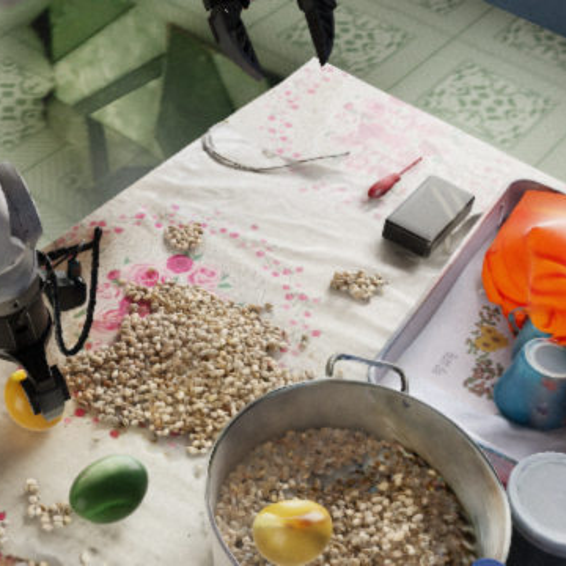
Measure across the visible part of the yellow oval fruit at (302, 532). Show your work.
Actual size: about 7.3 cm
Opposite edges: (251, 532), (331, 532)
Size in the image = 331 - 251 = 80 px
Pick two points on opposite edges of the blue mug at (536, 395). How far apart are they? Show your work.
Actual size: about 10.1 cm
Opposite edges: (536, 338), (536, 429)
Size in the image = 429 - 338 = 91 px
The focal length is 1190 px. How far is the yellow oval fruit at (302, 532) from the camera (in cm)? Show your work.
Distance from the camera = focal length * actual size / size in the image = 1190 * 7.3 / 80 = 108.6 cm
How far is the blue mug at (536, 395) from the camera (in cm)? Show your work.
Distance from the camera = focal length * actual size / size in the image = 1190 * 10.1 / 91 = 132.1 cm
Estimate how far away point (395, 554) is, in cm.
111.4
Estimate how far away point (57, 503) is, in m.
1.21
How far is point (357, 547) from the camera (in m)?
1.13
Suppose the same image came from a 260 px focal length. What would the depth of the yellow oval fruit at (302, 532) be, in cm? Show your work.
Distance from the camera = focal length * actual size / size in the image = 260 * 7.3 / 80 = 23.7 cm
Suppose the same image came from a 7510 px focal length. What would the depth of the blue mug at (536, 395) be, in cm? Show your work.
Distance from the camera = focal length * actual size / size in the image = 7510 * 10.1 / 91 = 833.5 cm
